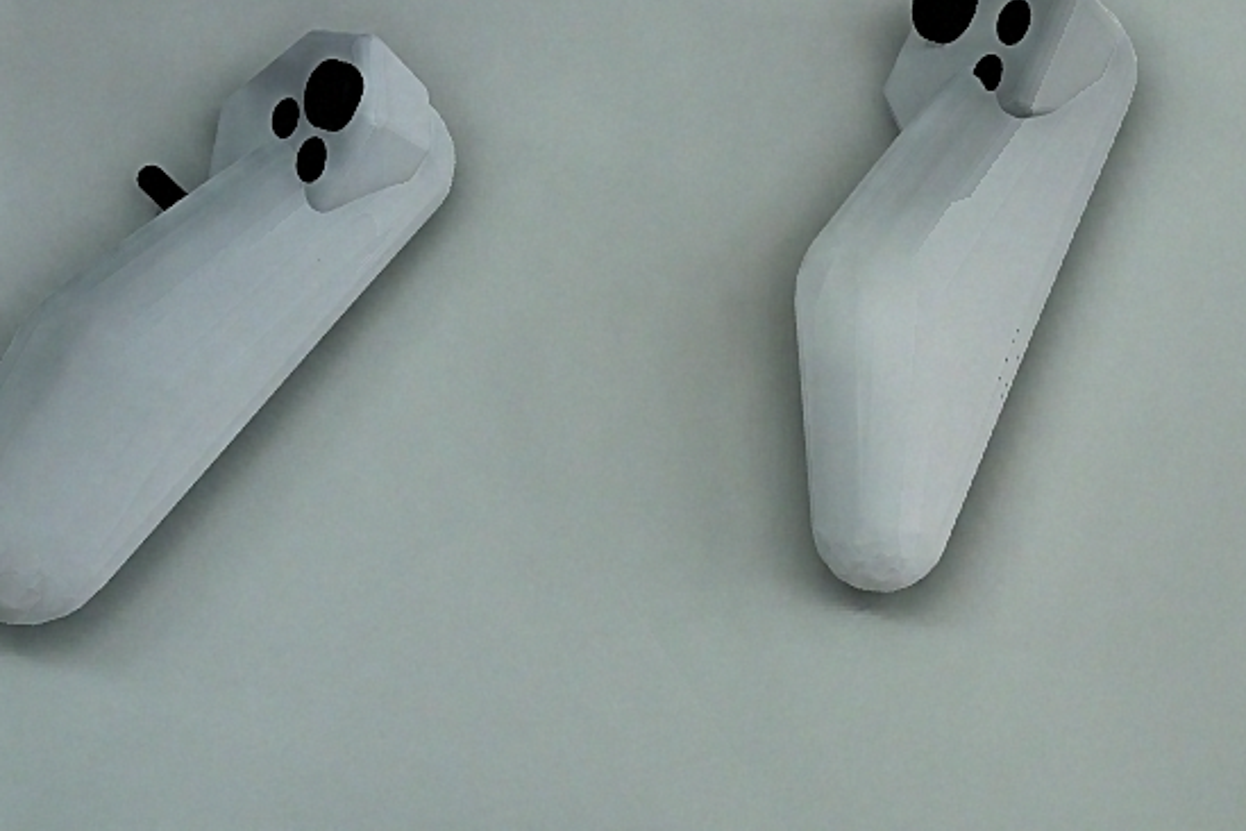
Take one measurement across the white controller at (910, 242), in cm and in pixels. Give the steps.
Actual size ≈ 4.7 cm
Edge pixels: (837, 212), (1045, 298)
Apparent size = √((1045 - 837)² + (298 - 212)²) = 225 px
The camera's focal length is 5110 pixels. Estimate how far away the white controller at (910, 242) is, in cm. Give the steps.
Distance = focal length × actual size / apparent size = 5110 × 4.7 / 225 = 106.7 cm
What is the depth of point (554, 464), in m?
1.05
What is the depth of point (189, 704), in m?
1.04
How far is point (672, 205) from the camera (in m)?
1.07
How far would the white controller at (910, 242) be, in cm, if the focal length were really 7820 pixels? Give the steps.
Distance = focal length × actual size / apparent size = 7820 × 4.7 / 225 = 163.4 cm
